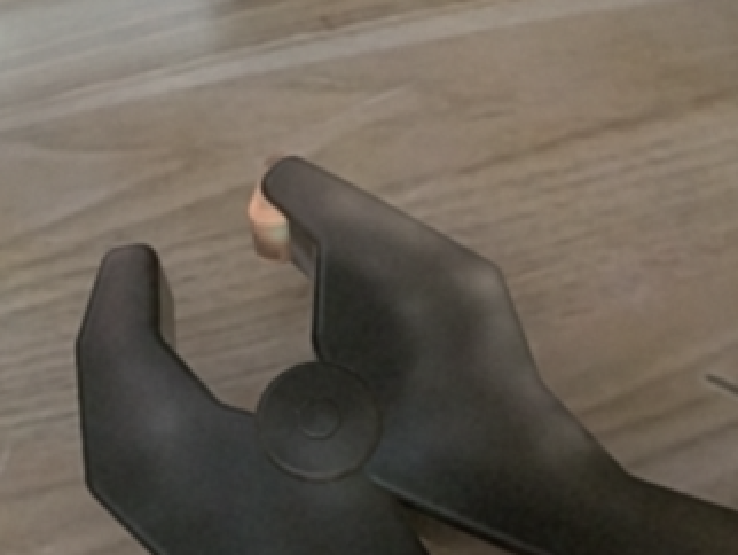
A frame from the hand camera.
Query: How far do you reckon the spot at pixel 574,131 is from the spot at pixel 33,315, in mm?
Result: approximately 134 mm
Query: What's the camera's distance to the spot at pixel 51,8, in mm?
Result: approximately 224 mm
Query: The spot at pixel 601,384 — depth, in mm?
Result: approximately 183 mm
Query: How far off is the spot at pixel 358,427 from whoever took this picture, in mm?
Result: approximately 113 mm
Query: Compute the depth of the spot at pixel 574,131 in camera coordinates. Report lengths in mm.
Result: approximately 210 mm
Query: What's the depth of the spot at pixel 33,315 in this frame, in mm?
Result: approximately 185 mm
